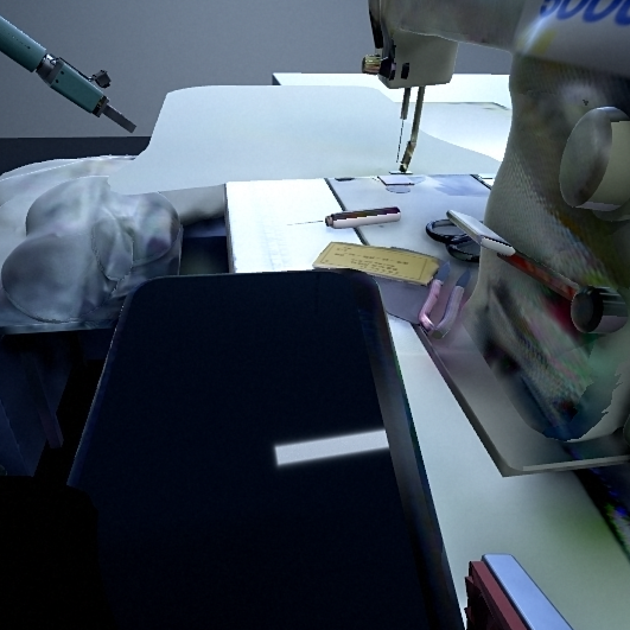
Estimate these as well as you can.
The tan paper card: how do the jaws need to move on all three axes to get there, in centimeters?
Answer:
7.0 centimetres to the right; 6.2 centimetres up; 31.2 centimetres forward
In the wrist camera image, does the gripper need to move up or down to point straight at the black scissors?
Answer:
up
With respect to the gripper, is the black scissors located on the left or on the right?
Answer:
right
